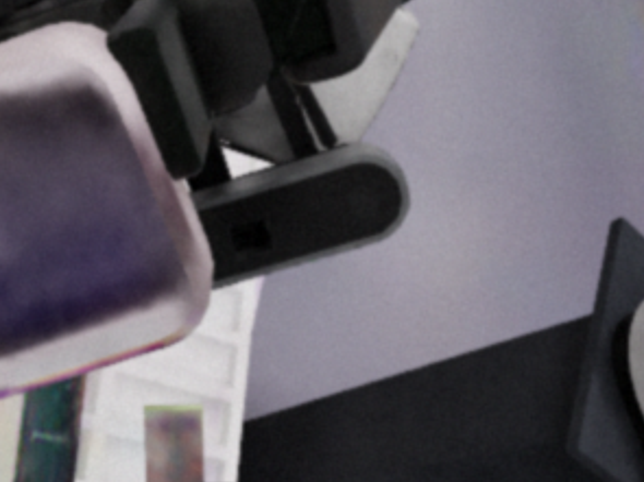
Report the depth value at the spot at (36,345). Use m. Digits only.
0.135
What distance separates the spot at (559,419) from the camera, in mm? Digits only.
809
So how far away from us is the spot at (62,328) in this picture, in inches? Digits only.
5.3
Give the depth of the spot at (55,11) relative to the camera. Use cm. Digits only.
19.1
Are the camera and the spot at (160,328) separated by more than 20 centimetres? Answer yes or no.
No
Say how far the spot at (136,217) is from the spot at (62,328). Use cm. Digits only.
2.1
